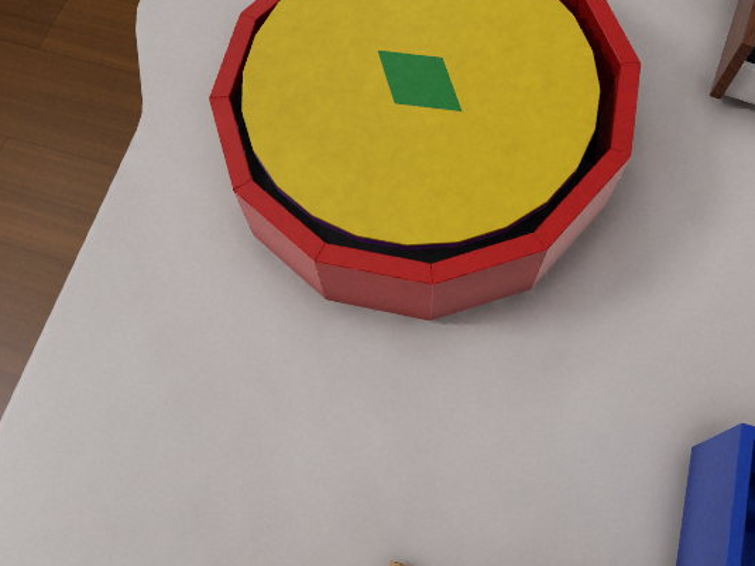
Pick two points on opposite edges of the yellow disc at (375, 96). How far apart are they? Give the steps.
Real span ≈ 12.5 cm
Edges: (243, 96), (599, 96)
Span in pixels = 599 - 243 = 356 px
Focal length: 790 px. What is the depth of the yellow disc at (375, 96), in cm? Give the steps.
Depth = focal length · real span / span in pixels = 790 · 12.5 / 356 = 27.7 cm
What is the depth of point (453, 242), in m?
0.255
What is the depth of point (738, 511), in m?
0.214
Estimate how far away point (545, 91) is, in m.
0.277
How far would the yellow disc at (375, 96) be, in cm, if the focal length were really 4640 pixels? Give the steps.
Depth = focal length · real span / span in pixels = 4640 · 12.5 / 356 = 162.9 cm
